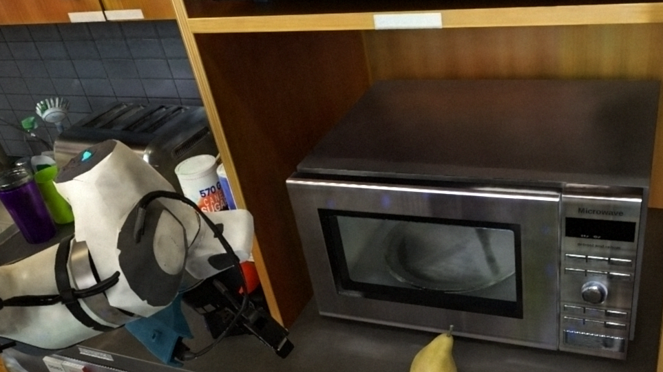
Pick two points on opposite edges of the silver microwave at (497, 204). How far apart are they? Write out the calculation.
Actual size ≈ 48.2 cm
Edge pixels: (286, 182), (646, 220)
Apparent size = sqrt((646 - 286)^2 + (220 - 182)^2) = 362 px
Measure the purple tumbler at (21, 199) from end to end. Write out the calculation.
Actual size ≈ 17.3 cm
Edge pixels: (7, 170), (43, 242)
Apparent size = sqrt((43 - 7)^2 + (242 - 170)^2) = 80 px
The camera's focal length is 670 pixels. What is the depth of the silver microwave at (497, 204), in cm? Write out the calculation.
Distance from the camera = focal length * actual size / apparent size = 670 * 48.2 / 362 = 89.2 cm
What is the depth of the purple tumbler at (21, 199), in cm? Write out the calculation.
Distance from the camera = focal length * actual size / apparent size = 670 * 17.3 / 80 = 144.9 cm
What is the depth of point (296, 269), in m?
1.116
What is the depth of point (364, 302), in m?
1.048
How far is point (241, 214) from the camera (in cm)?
73.5
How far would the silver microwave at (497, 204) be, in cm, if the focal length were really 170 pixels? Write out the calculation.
Distance from the camera = focal length * actual size / apparent size = 170 * 48.2 / 362 = 22.6 cm
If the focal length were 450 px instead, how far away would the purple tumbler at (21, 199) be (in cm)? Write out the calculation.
Distance from the camera = focal length * actual size / apparent size = 450 * 17.3 / 80 = 97.3 cm
